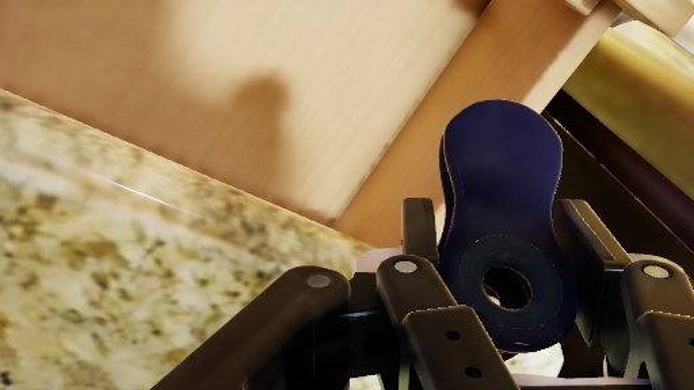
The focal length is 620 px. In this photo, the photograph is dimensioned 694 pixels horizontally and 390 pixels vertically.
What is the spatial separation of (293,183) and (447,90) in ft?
0.379

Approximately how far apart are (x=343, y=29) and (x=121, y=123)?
140mm

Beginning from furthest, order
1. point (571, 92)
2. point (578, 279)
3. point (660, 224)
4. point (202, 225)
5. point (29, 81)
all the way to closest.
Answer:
1. point (571, 92)
2. point (29, 81)
3. point (660, 224)
4. point (202, 225)
5. point (578, 279)

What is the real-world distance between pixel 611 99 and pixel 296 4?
19.2 cm

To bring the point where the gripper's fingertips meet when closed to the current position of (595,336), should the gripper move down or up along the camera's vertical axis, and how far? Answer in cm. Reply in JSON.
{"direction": "down", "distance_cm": 2.1}

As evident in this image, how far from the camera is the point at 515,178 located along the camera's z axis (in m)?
0.161

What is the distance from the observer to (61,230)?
203mm

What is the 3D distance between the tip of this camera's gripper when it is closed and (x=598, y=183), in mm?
206

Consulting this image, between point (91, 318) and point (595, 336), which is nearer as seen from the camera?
point (595, 336)

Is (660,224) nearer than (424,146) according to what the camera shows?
Yes

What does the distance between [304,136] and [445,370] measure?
1.012 feet

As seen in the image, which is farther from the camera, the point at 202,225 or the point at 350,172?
the point at 350,172

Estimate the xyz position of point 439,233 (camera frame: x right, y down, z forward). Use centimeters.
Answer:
(4.9, 2.0, 33.1)

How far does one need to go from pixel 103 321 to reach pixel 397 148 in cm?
21.6

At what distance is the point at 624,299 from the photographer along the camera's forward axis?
12.0cm

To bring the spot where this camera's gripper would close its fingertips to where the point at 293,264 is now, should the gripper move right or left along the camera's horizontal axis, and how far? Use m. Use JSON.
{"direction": "left", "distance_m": 0.058}

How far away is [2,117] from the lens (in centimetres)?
18.7

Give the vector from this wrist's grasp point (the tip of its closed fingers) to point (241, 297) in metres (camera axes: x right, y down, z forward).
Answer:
(-0.078, 0.028, 0.060)

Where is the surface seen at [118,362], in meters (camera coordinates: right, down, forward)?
(-0.087, 0.064, 0.237)

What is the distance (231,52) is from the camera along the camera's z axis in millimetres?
352

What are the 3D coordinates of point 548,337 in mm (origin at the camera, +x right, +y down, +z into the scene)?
(44, 31, 135)

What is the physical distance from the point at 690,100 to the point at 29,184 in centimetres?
30.8

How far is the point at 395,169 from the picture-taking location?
1.248 feet

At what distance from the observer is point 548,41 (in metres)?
0.299

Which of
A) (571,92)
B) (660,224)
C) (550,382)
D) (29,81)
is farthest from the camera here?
(571,92)

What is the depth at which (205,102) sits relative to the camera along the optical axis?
365mm

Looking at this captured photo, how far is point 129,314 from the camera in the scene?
22.6 centimetres
